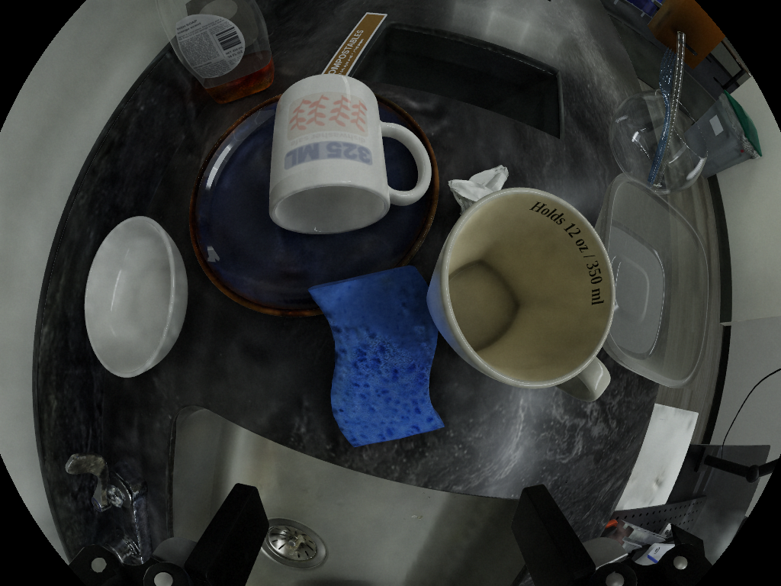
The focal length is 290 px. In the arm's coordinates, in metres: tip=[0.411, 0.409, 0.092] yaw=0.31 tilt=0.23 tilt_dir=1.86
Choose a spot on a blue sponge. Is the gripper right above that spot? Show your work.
Blue sponge: pixel (363, 404)
Spot straight below the gripper: (389, 416)
Offset right in the image: about -0.018 m
Offset up in the image: about 0.009 m
Image right, in the arm's axes = (cos(yaw), sin(yaw)) = (cos(0.31), sin(0.31)) = (0.952, 0.305)
Image up, in the arm's axes = (-sin(yaw), cos(yaw)) = (-0.305, 0.952)
Move = offset right * image right + offset up * image up = -0.018 * (0.952, 0.305) + 0.009 * (-0.305, 0.952) = (-0.020, 0.003) m
New position = tip + move = (0.411, 0.409) + (-0.020, 0.003) = (0.391, 0.412) m
Distance to move = sqrt((-0.020)^2 + 0.003^2) = 0.02022 m
Lined up (within 0.02 m)? 0.02022 >= 0.02, so no
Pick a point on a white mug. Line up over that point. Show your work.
White mug: pixel (318, 132)
Spot straight below the gripper: (389, 416)
Offset right in the image: about -0.043 m
Offset up in the image: about 0.171 m
Image right, in the arm's axes = (cos(yaw), sin(yaw)) = (cos(0.31), sin(0.31)) = (0.952, 0.305)
Image up, in the arm's axes = (-sin(yaw), cos(yaw)) = (-0.305, 0.952)
Move = offset right * image right + offset up * image up = -0.043 * (0.952, 0.305) + 0.171 * (-0.305, 0.952) = (-0.093, 0.150) m
New position = tip + move = (0.411, 0.409) + (-0.093, 0.150) = (0.318, 0.559) m
Distance to move = sqrt((-0.093)^2 + 0.150^2) = 0.176 m
Already lined up (within 0.02 m)? 0.176 >= 0.02, so no
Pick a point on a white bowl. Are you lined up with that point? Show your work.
White bowl: pixel (119, 316)
Spot straight below the gripper: (389, 416)
Offset right in the image: about -0.273 m
Offset up in the image: about 0.062 m
Image right, in the arm's axes = (cos(yaw), sin(yaw)) = (cos(0.31), sin(0.31)) = (0.952, 0.305)
Image up, in the arm's axes = (-sin(yaw), cos(yaw)) = (-0.305, 0.952)
Move = offset right * image right + offset up * image up = -0.273 * (0.952, 0.305) + 0.062 * (-0.305, 0.952) = (-0.279, -0.024) m
New position = tip + move = (0.411, 0.409) + (-0.279, -0.024) = (0.132, 0.385) m
Distance to move = sqrt((-0.279)^2 + (-0.024)^2) = 0.280 m
Lined up (within 0.02 m)? 0.280 >= 0.02, so no
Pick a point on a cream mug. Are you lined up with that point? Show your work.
Cream mug: pixel (515, 248)
Spot straight below the gripper: (389, 416)
Offset right in the image: about 0.084 m
Offset up in the image: about 0.112 m
Image right, in the arm's axes = (cos(yaw), sin(yaw)) = (cos(0.31), sin(0.31)) = (0.952, 0.305)
Image up, in the arm's axes = (-sin(yaw), cos(yaw)) = (-0.305, 0.952)
Move = offset right * image right + offset up * image up = 0.084 * (0.952, 0.305) + 0.112 * (-0.305, 0.952) = (0.046, 0.132) m
New position = tip + move = (0.411, 0.409) + (0.046, 0.132) = (0.457, 0.541) m
Distance to move = sqrt(0.046^2 + 0.132^2) = 0.140 m
Lined up (within 0.02 m)? 0.140 >= 0.02, so no
